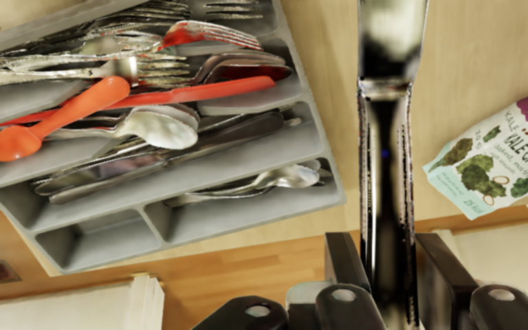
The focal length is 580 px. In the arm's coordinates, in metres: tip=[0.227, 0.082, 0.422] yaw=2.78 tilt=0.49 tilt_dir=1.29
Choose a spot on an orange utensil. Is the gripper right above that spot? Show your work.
Orange utensil: pixel (116, 90)
Where the gripper would land: above the picture
Gap right in the picture: about -0.139 m
Gap up in the picture: about -0.133 m
Picture right, in the arm's axes = (cos(yaw), sin(yaw)) = (cos(2.78), sin(2.78)) = (-0.935, 0.354)
Picture up, in the arm's axes = (-sin(yaw), cos(yaw)) = (-0.354, -0.935)
Move = gap right * picture right + gap up * picture up = -0.139 * (-0.935, 0.354) + (-0.133) * (-0.354, -0.935) = (0.177, 0.075) m
Goal = tip + move = (0.227, 0.082) + (0.177, 0.075) = (0.404, 0.157) m
Length of the move = sqrt(0.177^2 + 0.075^2) = 0.192 m
Lined up (within 0.02 m)? 0.192 >= 0.02, so no
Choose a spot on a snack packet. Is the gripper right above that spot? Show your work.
Snack packet: pixel (489, 184)
Where the gripper would land: above the picture
Gap right in the picture: about 0.188 m
Gap up in the picture: about -0.251 m
Picture right, in the arm's axes = (cos(yaw), sin(yaw)) = (cos(2.78), sin(2.78)) = (-0.935, 0.354)
Picture up, in the arm's axes = (-sin(yaw), cos(yaw)) = (-0.354, -0.935)
Move = gap right * picture right + gap up * picture up = 0.188 * (-0.935, 0.354) + (-0.251) * (-0.354, -0.935) = (-0.087, 0.301) m
Goal = tip + move = (0.227, 0.082) + (-0.087, 0.301) = (0.140, 0.383) m
Length of the move = sqrt((-0.087)^2 + 0.301^2) = 0.313 m
Lined up (within 0.02 m)? 0.313 >= 0.02, so no
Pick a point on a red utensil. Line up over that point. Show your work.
Red utensil: pixel (174, 98)
Where the gripper would land: above the picture
Gap right in the picture: about -0.095 m
Gap up in the picture: about -0.143 m
Picture right, in the arm's axes = (cos(yaw), sin(yaw)) = (cos(2.78), sin(2.78)) = (-0.935, 0.354)
Picture up, in the arm's axes = (-sin(yaw), cos(yaw)) = (-0.354, -0.935)
Move = gap right * picture right + gap up * picture up = -0.095 * (-0.935, 0.354) + (-0.143) * (-0.354, -0.935) = (0.139, 0.100) m
Goal = tip + move = (0.227, 0.082) + (0.139, 0.100) = (0.366, 0.182) m
Length of the move = sqrt(0.139^2 + 0.100^2) = 0.171 m
Lined up already (within 0.02 m)? 0.171 >= 0.02, so no
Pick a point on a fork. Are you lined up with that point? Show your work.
Fork: pixel (129, 69)
Where the gripper would land: above the picture
Gap right in the picture: about -0.130 m
Gap up in the picture: about -0.127 m
Picture right, in the arm's axes = (cos(yaw), sin(yaw)) = (cos(2.78), sin(2.78)) = (-0.935, 0.354)
Picture up, in the arm's axes = (-sin(yaw), cos(yaw)) = (-0.354, -0.935)
Move = gap right * picture right + gap up * picture up = -0.130 * (-0.935, 0.354) + (-0.127) * (-0.354, -0.935) = (0.167, 0.073) m
Goal = tip + move = (0.227, 0.082) + (0.167, 0.073) = (0.394, 0.155) m
Length of the move = sqrt(0.167^2 + 0.073^2) = 0.182 m
Lined up (within 0.02 m)? 0.182 >= 0.02, so no
